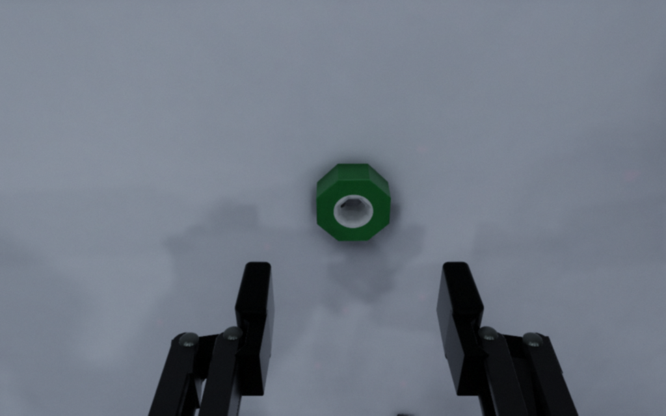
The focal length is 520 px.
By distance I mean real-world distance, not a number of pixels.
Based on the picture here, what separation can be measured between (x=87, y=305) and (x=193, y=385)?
131mm

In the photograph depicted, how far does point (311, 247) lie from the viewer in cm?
20.9

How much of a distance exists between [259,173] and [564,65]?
0.360ft

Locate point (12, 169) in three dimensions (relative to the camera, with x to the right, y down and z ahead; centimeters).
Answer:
(-11.6, -1.4, 19.0)

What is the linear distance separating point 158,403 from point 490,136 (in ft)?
0.443

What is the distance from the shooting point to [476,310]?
0.421 ft

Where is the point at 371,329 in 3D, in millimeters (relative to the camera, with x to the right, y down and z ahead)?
(17, 54, 234)

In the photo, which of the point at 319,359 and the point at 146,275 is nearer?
the point at 146,275

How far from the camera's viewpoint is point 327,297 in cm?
22.4

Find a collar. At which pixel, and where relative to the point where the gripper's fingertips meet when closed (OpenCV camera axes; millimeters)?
[376,195], offset (9, -28, 34)

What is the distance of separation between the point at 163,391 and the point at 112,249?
11.3 centimetres

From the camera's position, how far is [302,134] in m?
0.183

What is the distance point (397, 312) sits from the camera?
228 millimetres

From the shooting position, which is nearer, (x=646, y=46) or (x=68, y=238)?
(x=646, y=46)

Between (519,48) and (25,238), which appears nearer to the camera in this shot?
(519,48)

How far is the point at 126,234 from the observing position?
0.206 m

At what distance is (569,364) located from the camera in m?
0.246

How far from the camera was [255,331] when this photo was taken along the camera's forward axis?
0.410 feet
